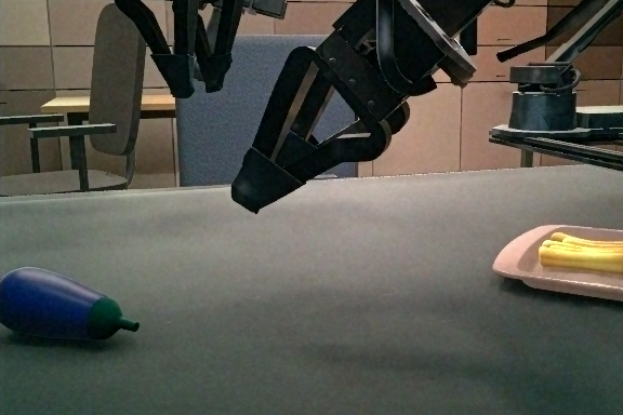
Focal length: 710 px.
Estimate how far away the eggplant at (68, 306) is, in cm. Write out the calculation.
Real span ≈ 2.9 cm
Edge pixels: (64, 338), (73, 280)
Span in the image = √((73 − 64)² + (338 − 280)²) = 59 px
Depth = focal length × real span ÷ span in the image = 710 × 2.9 ÷ 59 = 34.9 cm
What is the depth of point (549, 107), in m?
1.11
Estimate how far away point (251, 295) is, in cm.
42.8
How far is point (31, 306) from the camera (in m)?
0.35
